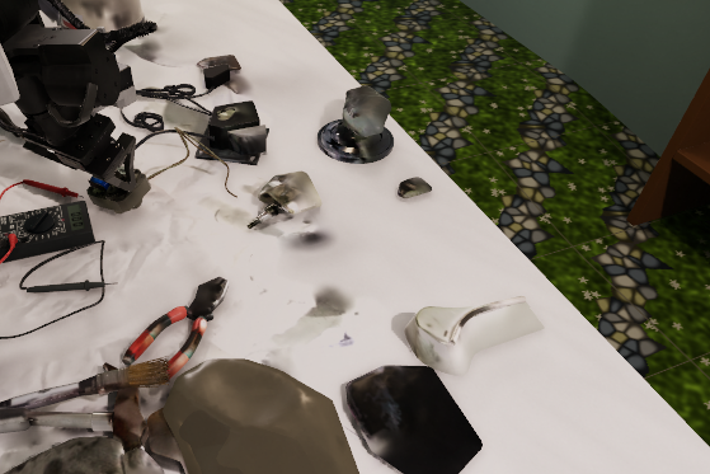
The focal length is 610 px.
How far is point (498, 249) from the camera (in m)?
0.82
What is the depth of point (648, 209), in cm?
162.7
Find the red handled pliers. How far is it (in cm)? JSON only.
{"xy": [211, 300], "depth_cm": 73.7}
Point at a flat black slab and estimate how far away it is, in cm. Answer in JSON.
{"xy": [424, 433], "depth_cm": 62.3}
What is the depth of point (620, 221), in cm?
168.4
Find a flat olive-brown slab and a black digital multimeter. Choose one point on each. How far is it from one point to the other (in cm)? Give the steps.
Flat olive-brown slab: at (239, 465), depth ≈ 58.0 cm
Black digital multimeter: at (66, 234), depth ≈ 79.3 cm
Difference in the image plane ≈ 34.5 cm
Depth difference = 79.3 − 58.0 = 21.3 cm
Total distance = √(difference in the image plane² + depth difference²) = √(34.5² + 21.3²) = 40.5 cm
